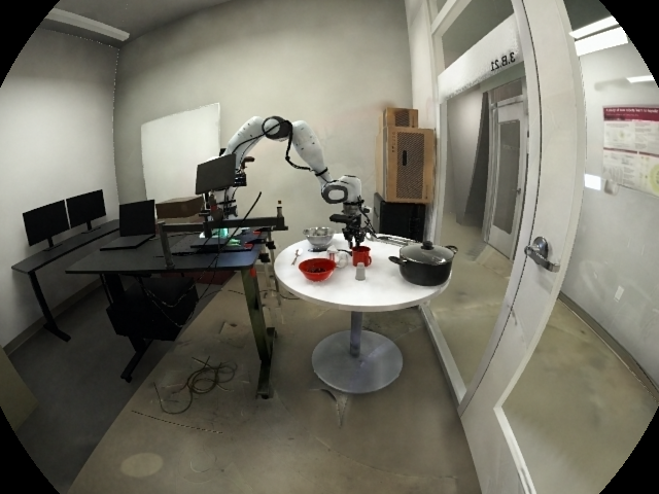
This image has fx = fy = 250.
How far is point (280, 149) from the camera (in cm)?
235.8
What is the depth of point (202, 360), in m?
1.46
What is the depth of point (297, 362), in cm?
151.5
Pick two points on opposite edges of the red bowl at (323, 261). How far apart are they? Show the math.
True size ≈ 13.8 cm
Edges: (299, 270), (333, 270)
Apparent size = 333 - 299 = 34 px
